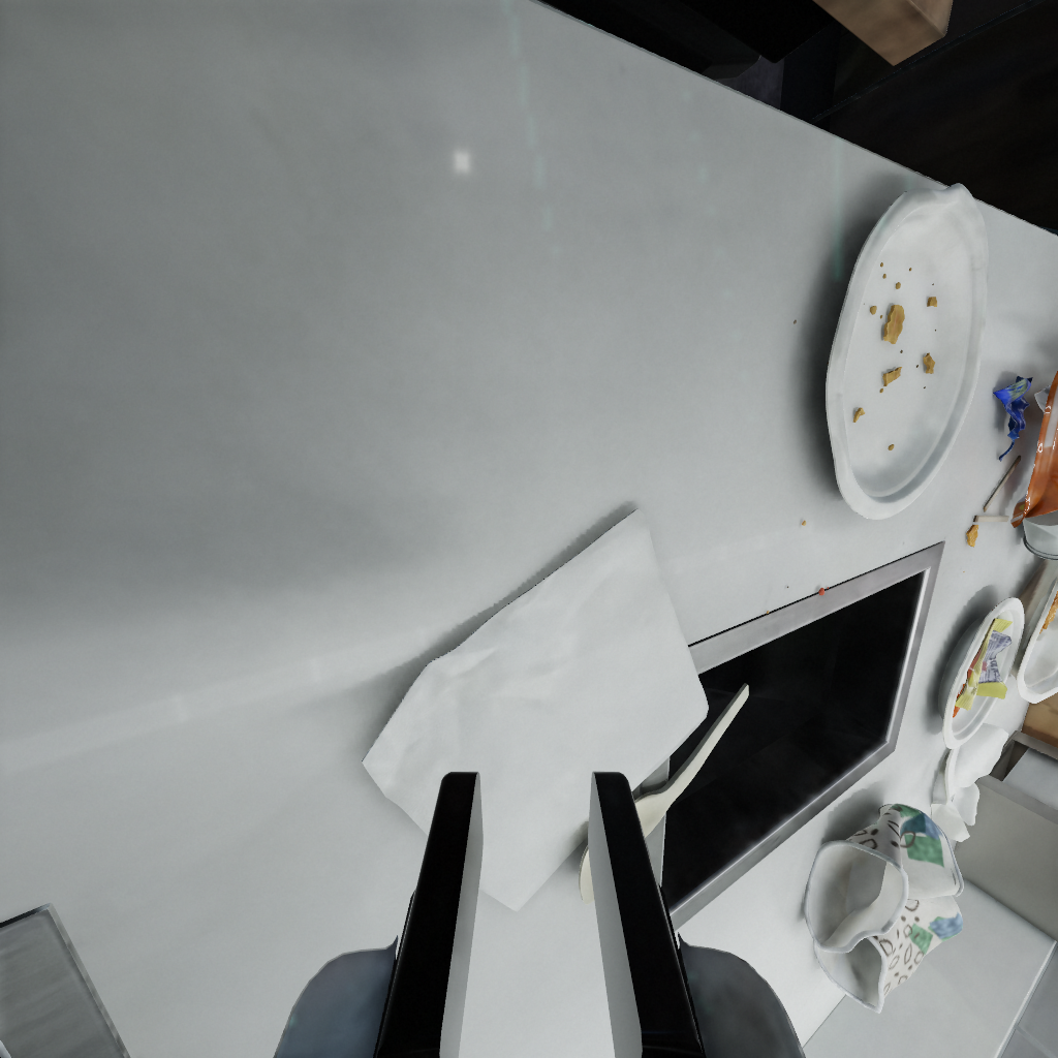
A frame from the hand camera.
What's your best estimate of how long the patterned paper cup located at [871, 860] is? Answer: 5.0 inches
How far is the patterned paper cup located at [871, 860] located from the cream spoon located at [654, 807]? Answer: 13.0 inches
